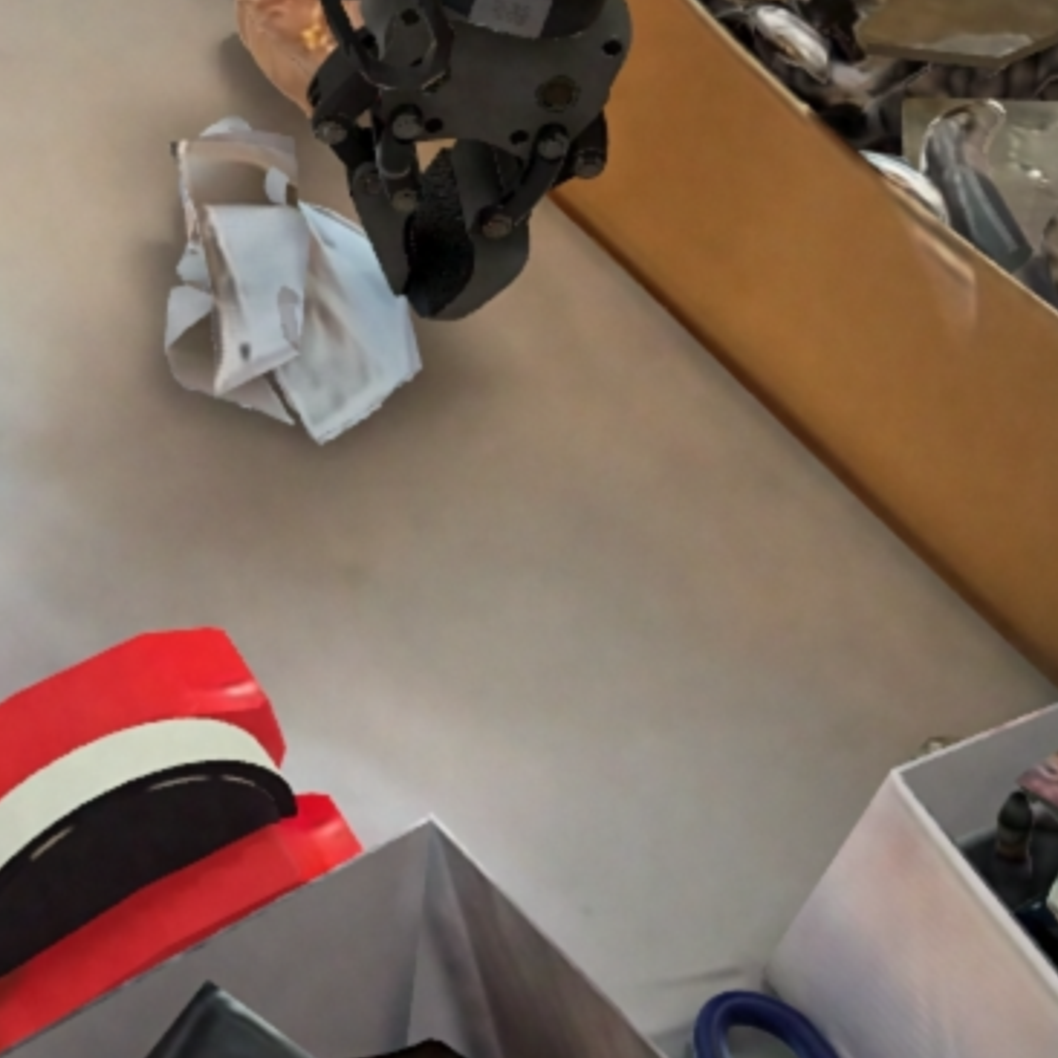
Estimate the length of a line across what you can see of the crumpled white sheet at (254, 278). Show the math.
Real size ≈ 10.8 cm
Endpoints: (170, 144), (347, 427)
Apparent size = √((347 − 170)² + (427 − 144)²) = 334 px
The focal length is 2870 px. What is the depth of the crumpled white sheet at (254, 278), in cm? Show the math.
Depth = focal length × real size ÷ apparent size = 2870 × 10.8 ÷ 334 = 92.8 cm
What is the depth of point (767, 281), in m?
0.896
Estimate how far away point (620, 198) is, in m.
0.946
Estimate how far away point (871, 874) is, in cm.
70.5
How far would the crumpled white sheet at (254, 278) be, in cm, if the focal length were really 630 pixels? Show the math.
Depth = focal length × real size ÷ apparent size = 630 × 10.8 ÷ 334 = 20.4 cm
